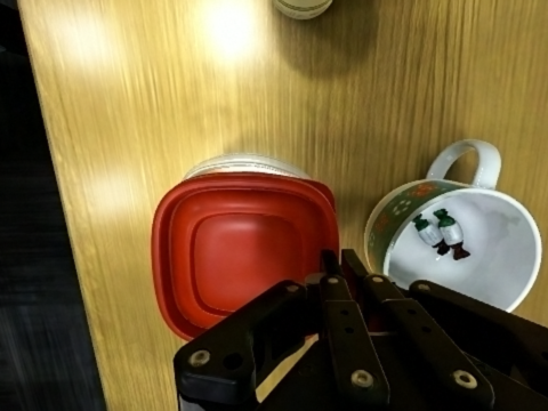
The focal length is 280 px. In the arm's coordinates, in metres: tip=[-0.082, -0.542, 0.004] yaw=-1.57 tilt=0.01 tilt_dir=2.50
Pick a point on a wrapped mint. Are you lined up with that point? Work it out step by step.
Wrapped mint: at (428, 236)
Spot straight below the gripper: (323, 233)
Offset right in the picture ≈ 0.111 m
Offset up in the picture ≈ -0.019 m
Picture right, in the arm's axes = (cos(yaw), sin(yaw)) = (cos(-1.57), sin(-1.57)) = (0.001, -1.000)
Picture up, in the arm's axes = (-sin(yaw), cos(yaw)) = (1.000, 0.001)
Move = offset right × picture right + offset up × picture up = 0.111 × (0.001, -1.000) + (-0.019) × (1.000, 0.001) = (-0.019, -0.111) m
Goal = tip + move = (-0.082, -0.542) + (-0.019, -0.111) = (-0.101, -0.653) m
Length of the move = √((-0.019)² + (-0.111)²) = 0.113 m
Lined up (within 0.02 m)? 0.113 ≥ 0.02, so no
